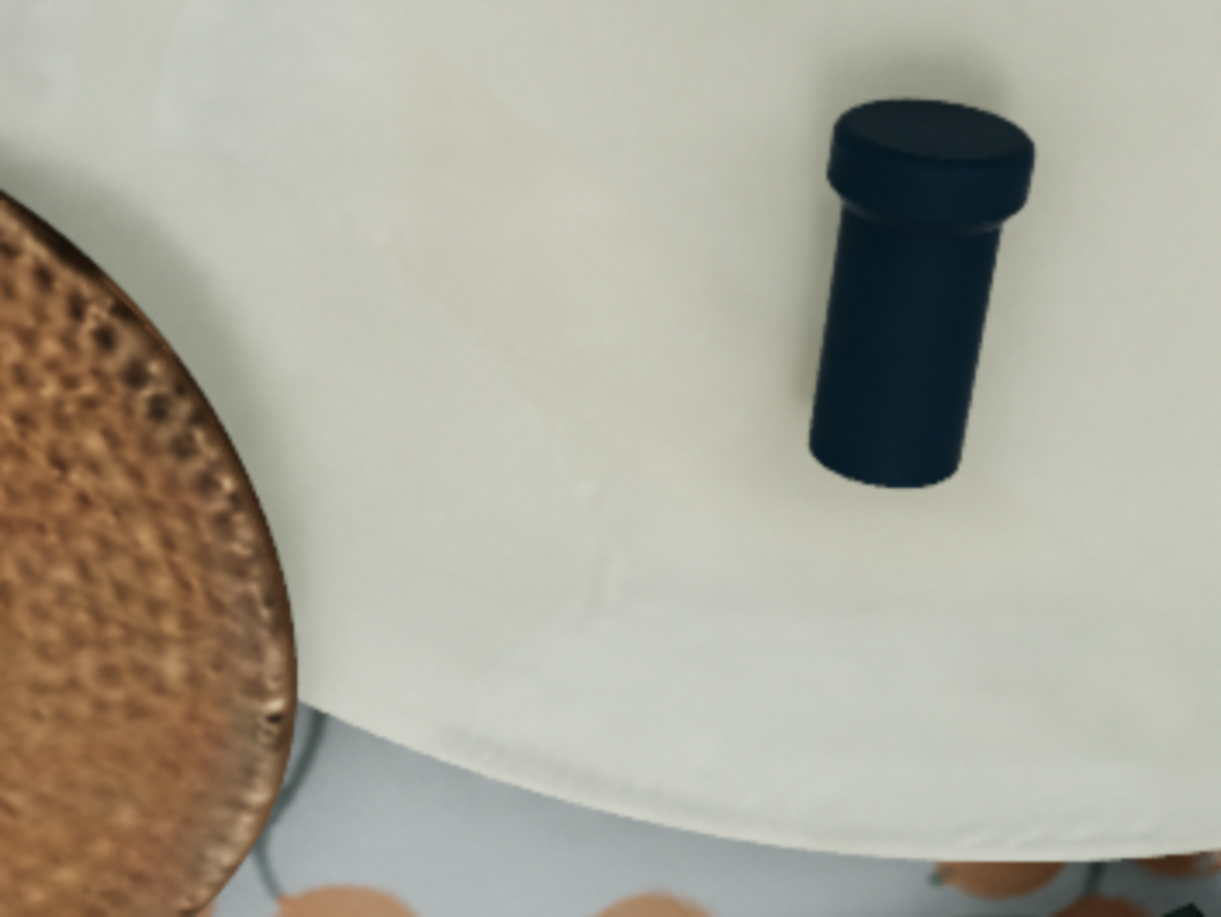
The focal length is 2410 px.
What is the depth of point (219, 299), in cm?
34.0
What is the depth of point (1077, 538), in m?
0.359
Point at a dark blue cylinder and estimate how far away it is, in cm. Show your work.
Position in the image: (956, 185)
Opposite edges: (901, 487), (936, 100)
Size in pixels = sqrt((936 - 901)^2 + (487 - 100)^2) = 389 px
Actual size: about 5.3 cm
Depth = focal length * actual size / size in pixels = 2410 * 5.3 / 389 = 32.8 cm
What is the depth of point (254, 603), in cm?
33.0
